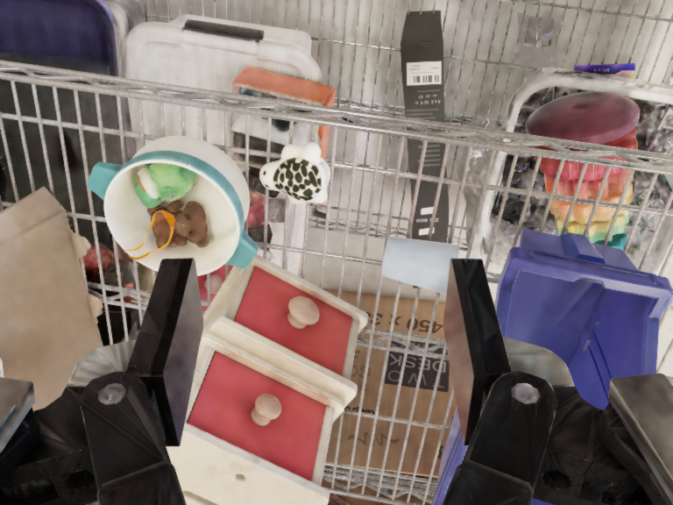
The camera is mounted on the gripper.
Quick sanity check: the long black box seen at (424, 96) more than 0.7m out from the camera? Yes
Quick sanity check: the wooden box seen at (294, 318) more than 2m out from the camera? No
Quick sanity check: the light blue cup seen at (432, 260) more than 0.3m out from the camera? Yes
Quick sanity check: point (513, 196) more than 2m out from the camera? No
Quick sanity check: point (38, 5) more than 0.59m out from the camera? Yes
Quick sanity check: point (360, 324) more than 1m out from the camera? No
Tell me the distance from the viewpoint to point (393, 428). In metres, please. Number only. 1.353
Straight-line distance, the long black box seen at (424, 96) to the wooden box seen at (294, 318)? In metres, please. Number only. 0.550
